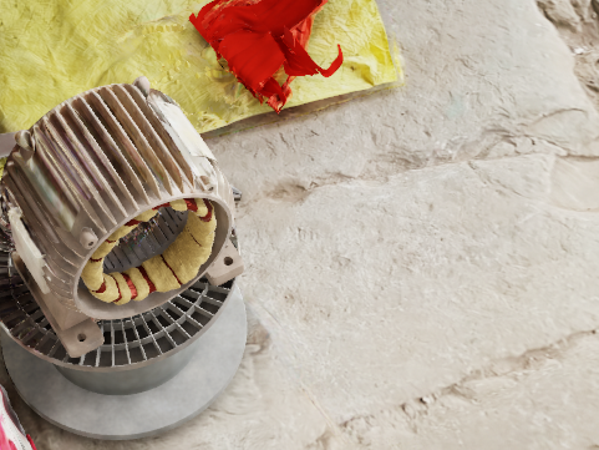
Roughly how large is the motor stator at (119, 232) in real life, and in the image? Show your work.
Actual size ≈ 21.9 cm
Opposite edges: (56, 107), (157, 306)
Size in pixels = sqrt((157 - 56)^2 + (306 - 107)^2) = 223 px
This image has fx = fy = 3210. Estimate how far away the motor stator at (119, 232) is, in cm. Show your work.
Depth = focal length * actual size / size in pixels = 3210 * 21.9 / 223 = 315.2 cm
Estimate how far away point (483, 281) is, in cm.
319.8
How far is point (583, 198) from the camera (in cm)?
327.2
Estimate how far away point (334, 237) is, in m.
3.250
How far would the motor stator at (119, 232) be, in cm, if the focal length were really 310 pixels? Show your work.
Depth = focal length * actual size / size in pixels = 310 * 21.9 / 223 = 30.4 cm
